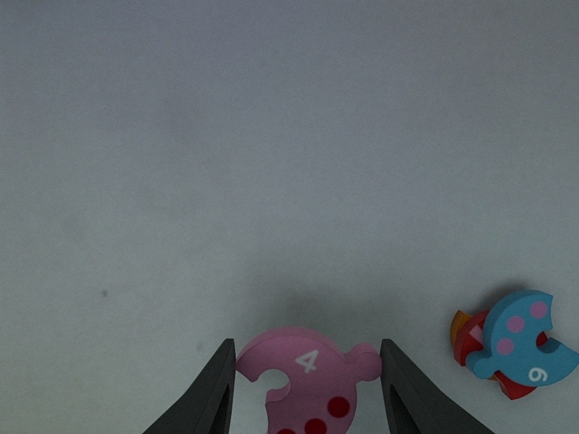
Question: What's the depth of pixel (x=475, y=320) in this frame? I need it in m.
Answer: 0.191m

Question: Pick the farther one: pixel (x=567, y=374) or pixel (x=277, y=413).
Answer: pixel (x=567, y=374)

Question: Please tell me the depth of pixel (x=259, y=363) as seen from the camera. I need it in m.
Answer: 0.130m

Question: If you stretched a string from pixel (x=475, y=320) straight to pixel (x=259, y=363), how long would it be? I need it in m.
Answer: 0.128m

Question: Report the depth value at pixel (x=176, y=405). I need it in m.
Answer: 0.090m

Question: Compare the depth of pixel (x=475, y=347) and pixel (x=324, y=370); which is closer to the camera?
Answer: pixel (x=324, y=370)

